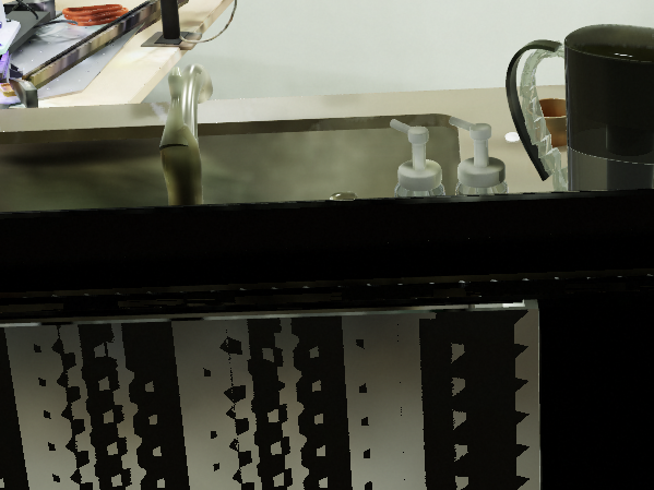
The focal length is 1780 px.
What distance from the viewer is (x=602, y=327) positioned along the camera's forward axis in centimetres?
212.1

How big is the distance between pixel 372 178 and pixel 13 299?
68.1cm

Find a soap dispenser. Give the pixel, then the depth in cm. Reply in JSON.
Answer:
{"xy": [491, 170], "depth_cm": 208.6}

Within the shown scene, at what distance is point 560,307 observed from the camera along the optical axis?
6.925 feet

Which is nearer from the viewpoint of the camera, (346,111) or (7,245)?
(7,245)

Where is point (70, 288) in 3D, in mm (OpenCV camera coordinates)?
(-308, 52, 2129)

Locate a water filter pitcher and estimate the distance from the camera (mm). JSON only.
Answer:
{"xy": [651, 126], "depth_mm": 2037}

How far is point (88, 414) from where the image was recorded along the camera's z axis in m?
2.198

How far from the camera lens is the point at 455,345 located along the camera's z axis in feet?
7.009

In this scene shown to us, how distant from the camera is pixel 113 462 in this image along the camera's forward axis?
221.8 cm

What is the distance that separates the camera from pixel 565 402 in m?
2.167

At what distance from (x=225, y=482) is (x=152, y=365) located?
0.632ft

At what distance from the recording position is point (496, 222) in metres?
2.048

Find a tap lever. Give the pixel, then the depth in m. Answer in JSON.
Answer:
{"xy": [175, 88], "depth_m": 2.139}

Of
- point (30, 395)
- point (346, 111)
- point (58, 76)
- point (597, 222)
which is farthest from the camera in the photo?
point (58, 76)

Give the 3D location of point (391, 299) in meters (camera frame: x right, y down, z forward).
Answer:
(0.077, 0.065, 2.132)

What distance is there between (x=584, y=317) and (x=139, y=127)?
80.2 centimetres

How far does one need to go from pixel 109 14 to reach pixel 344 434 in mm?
1257

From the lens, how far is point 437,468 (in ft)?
7.231
